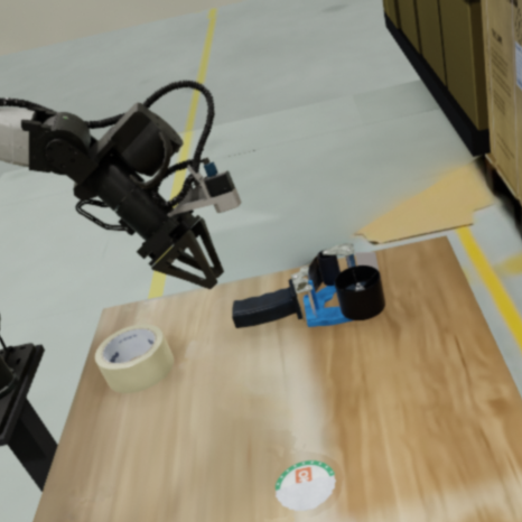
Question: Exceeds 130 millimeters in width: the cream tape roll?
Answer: no

